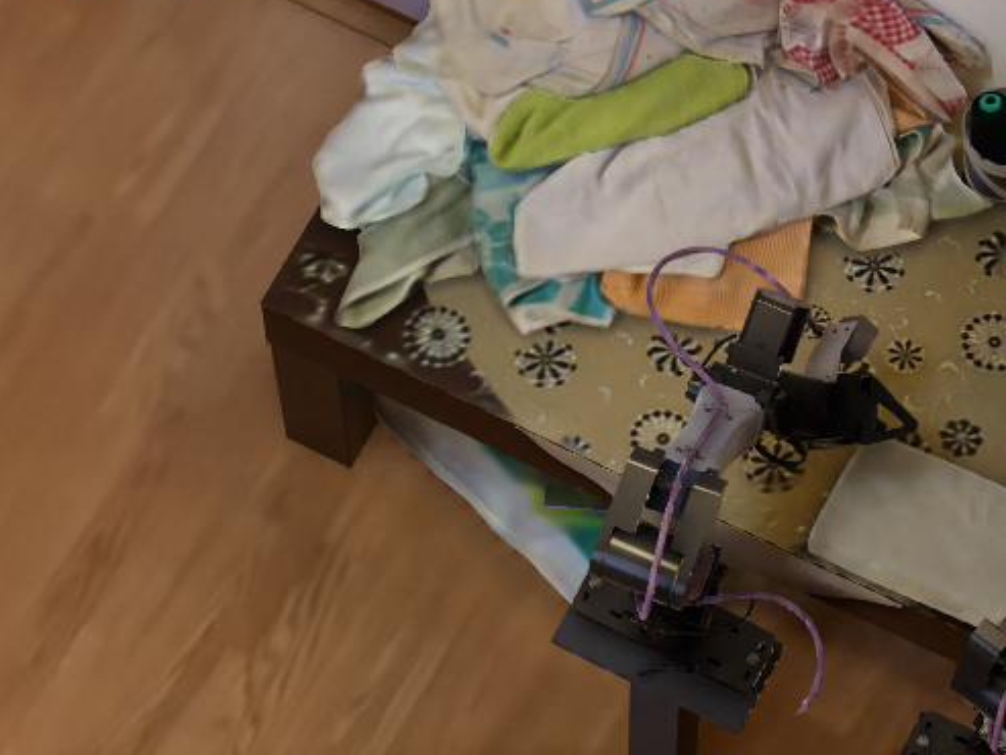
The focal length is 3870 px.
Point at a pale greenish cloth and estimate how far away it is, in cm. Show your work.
Position in the image: (866, 219)
Edges: (838, 236), (952, 166)
Size in the image = √((952 − 838)² + (236 − 166)²) = 134 px
True size ≈ 14.4 cm
Distance from the camera = focal length × true size / size in the image = 3870 × 14.4 / 134 = 415.9 cm
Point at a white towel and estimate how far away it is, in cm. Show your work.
Position in the image: (629, 207)
Edges: (514, 246), (881, 105)
Size in the image = √((881 − 514)² + (246 − 105)²) = 393 px
True size ≈ 41.6 cm
Distance from the camera = focal length × true size / size in the image = 3870 × 41.6 / 393 = 409.6 cm
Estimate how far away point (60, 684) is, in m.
4.377
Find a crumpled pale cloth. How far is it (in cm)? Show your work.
Position in the image: (390, 141)
Edges: (351, 228), (434, 79)
Size in the image = √((434 − 351)² + (228 − 79)²) = 171 px
True size ≈ 18.0 cm
Distance from the camera = focal length × true size / size in the image = 3870 × 18.0 / 171 = 407.4 cm
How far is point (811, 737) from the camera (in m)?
4.322
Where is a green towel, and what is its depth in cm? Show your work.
Position in the image: (602, 125)
Edges: (487, 140), (756, 76)
Size in the image = √((756 − 487)² + (140 − 76)²) = 277 px
True size ≈ 28.8 cm
Distance from the camera = focal length × true size / size in the image = 3870 × 28.8 / 277 = 402.4 cm
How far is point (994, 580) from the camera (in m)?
3.871
